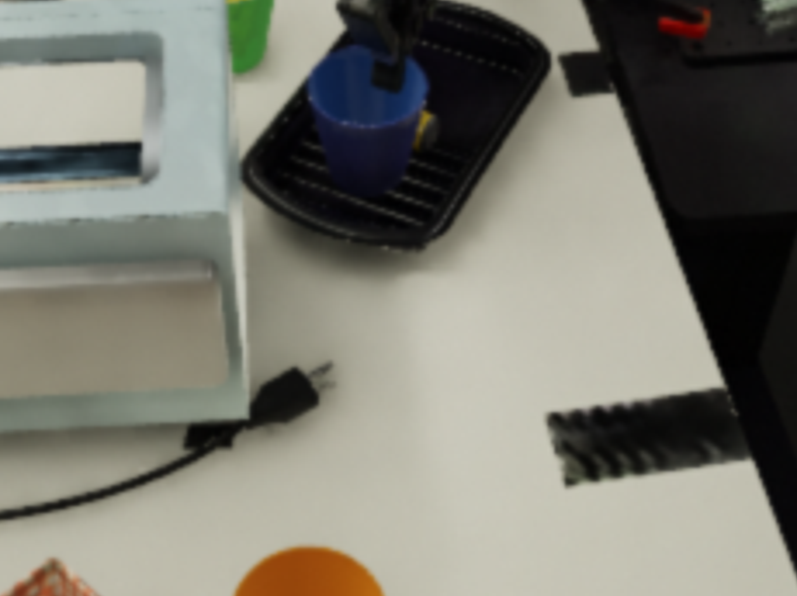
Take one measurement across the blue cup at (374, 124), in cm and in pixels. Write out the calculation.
Physical size ≈ 6.8 cm
Edge pixels: (312, 110), (415, 133)
Size in the image = √((415 − 312)² + (133 − 110)²) = 106 px
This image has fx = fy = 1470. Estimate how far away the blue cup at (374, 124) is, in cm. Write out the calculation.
Depth = focal length × physical size ÷ size in the image = 1470 × 6.8 ÷ 106 = 94.3 cm
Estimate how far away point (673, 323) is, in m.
0.93
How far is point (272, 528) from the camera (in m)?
0.83
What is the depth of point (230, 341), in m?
0.80
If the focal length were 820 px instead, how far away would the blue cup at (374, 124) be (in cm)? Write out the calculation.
Depth = focal length × physical size ÷ size in the image = 820 × 6.8 ÷ 106 = 52.6 cm
